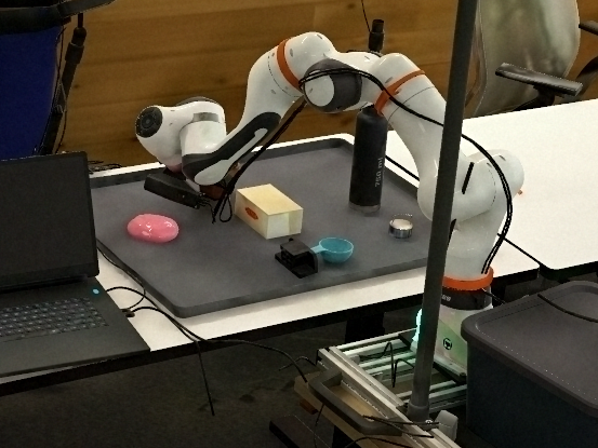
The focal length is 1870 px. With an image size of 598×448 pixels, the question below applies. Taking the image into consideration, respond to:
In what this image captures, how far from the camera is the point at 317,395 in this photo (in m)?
3.454

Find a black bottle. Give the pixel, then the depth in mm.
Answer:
[360,181], 4097 mm

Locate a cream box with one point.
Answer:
(252, 207)

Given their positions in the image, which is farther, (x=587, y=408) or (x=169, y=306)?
(x=169, y=306)

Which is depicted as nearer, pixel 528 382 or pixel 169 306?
pixel 528 382

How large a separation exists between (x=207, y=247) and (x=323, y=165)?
0.540 metres

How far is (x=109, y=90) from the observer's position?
19.110ft

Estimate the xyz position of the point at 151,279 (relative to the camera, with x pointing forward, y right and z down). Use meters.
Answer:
(3.751, -0.295, 0.111)

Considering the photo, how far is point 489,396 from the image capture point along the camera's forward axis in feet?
10.945

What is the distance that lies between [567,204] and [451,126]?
1.246 m

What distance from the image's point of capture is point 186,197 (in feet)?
12.918

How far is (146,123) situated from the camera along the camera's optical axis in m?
3.830

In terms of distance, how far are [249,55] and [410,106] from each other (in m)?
2.587

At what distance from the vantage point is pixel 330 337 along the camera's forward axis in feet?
16.956

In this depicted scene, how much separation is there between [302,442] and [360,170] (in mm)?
855

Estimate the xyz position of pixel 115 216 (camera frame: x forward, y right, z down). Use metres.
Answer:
(3.993, -0.393, -0.016)

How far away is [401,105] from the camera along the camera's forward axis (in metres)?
3.484

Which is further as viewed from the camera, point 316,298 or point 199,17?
point 199,17

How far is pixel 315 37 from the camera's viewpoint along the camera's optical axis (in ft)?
11.944
